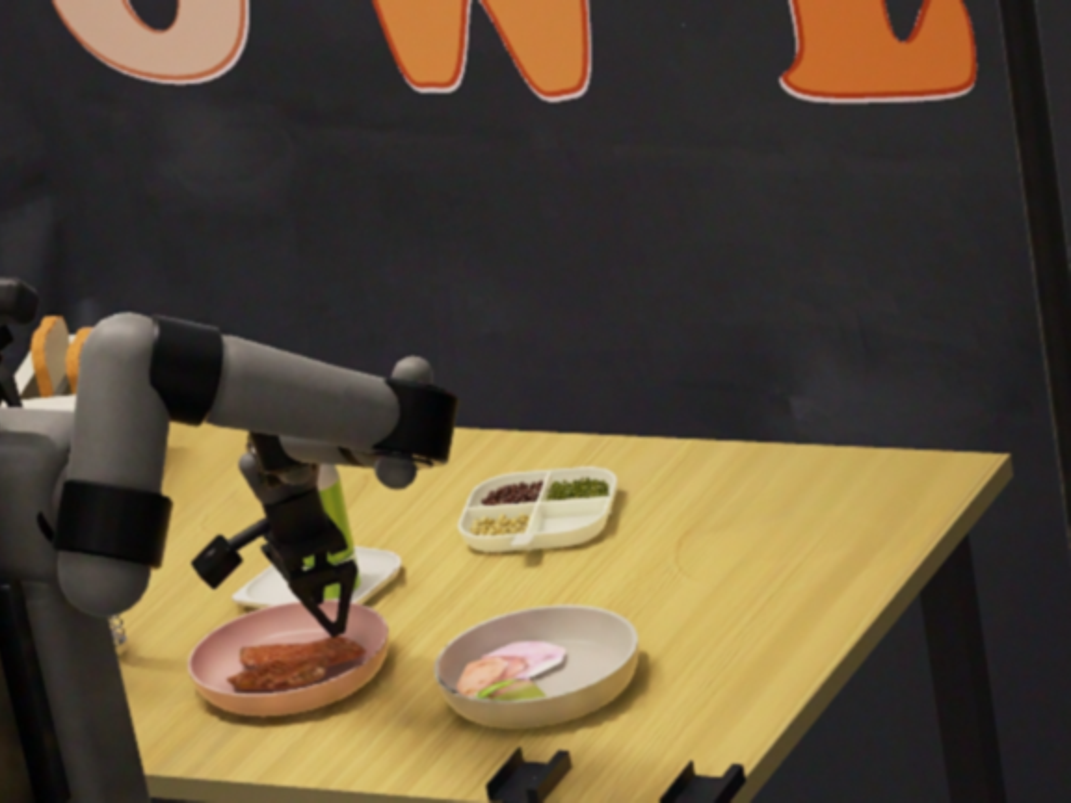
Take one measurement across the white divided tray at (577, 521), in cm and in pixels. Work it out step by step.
Actual size ~ 16.0 cm
Opposite edges: (461, 516), (611, 503)
Apparent size = sqrt((611 - 461)**2 + (516 - 503)**2) = 151 px
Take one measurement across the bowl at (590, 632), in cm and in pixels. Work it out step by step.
Actual size ~ 19.2 cm
Opposite edges: (437, 683), (637, 650)
Apparent size = sqrt((637 - 437)**2 + (683 - 650)**2) = 203 px
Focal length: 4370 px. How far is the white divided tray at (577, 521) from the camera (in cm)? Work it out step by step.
Distance = focal length * actual size / apparent size = 4370 * 16.0 / 151 = 463.0 cm
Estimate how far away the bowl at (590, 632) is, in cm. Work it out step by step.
Distance = focal length * actual size / apparent size = 4370 * 19.2 / 203 = 413.3 cm
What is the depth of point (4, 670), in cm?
380.5
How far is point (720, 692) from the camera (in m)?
4.093
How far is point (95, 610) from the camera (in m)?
3.724
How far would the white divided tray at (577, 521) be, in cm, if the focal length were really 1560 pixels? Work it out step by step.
Distance = focal length * actual size / apparent size = 1560 * 16.0 / 151 = 165.3 cm
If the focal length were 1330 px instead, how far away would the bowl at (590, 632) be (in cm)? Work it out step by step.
Distance = focal length * actual size / apparent size = 1330 * 19.2 / 203 = 125.8 cm
